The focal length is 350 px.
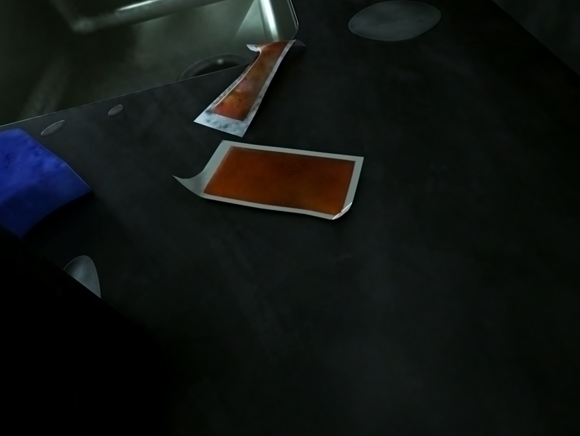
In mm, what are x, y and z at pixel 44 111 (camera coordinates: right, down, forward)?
(-366, -158, 519)

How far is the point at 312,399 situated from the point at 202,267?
0.224ft

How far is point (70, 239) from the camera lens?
170 millimetres

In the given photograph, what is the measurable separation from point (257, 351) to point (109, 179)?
0.13 m

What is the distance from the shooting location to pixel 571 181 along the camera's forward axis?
13.9 centimetres

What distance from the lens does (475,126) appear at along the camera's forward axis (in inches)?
6.51

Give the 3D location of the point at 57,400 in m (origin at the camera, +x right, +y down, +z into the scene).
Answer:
(-0.051, 0.040, 0.077)

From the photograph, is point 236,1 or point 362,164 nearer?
point 362,164

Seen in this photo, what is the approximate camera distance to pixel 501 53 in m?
0.19

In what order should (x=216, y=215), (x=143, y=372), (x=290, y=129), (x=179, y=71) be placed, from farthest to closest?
(x=179, y=71) → (x=290, y=129) → (x=216, y=215) → (x=143, y=372)

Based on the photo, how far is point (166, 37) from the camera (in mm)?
609

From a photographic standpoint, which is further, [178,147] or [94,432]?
[178,147]

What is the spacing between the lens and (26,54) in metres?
0.53

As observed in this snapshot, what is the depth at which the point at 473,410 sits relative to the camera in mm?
102

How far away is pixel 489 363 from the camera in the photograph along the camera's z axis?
0.354 ft

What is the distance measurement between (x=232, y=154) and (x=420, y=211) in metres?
0.10

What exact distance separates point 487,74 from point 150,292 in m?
0.20
